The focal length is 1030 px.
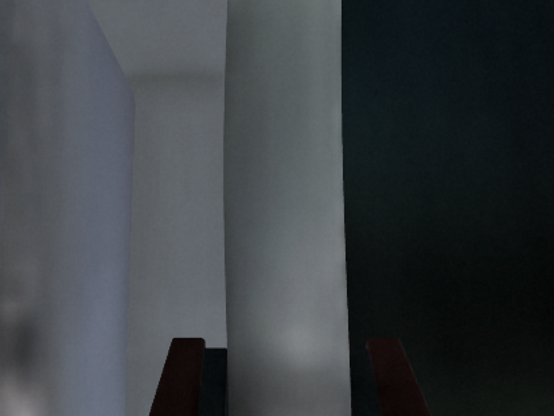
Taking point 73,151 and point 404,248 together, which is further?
point 404,248

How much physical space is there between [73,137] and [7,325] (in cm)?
3.0

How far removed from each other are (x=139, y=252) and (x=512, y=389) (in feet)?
0.290

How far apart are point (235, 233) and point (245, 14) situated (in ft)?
0.092

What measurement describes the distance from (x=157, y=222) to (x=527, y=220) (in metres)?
0.084

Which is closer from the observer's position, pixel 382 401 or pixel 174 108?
pixel 382 401

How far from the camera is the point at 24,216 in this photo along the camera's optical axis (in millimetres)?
139

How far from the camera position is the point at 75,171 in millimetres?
152

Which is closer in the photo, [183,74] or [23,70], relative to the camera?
[23,70]

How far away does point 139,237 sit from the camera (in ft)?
0.715

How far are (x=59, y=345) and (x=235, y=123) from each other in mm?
41

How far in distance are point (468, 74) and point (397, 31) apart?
0.77 inches

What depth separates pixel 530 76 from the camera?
9.50 inches

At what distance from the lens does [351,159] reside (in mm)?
238

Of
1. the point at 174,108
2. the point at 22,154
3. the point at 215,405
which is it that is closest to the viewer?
the point at 215,405

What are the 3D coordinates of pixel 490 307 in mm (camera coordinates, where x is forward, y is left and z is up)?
(233, -48, -22)

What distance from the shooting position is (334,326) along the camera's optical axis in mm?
124

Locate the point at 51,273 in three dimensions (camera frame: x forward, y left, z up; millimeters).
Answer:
(140, 31, -9)

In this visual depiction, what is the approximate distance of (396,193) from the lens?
237 mm

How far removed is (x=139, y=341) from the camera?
215mm

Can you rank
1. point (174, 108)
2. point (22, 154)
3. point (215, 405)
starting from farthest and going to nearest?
1. point (174, 108)
2. point (22, 154)
3. point (215, 405)

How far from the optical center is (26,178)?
5.49 inches

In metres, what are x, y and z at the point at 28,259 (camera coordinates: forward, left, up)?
(0.138, 0.033, -0.007)
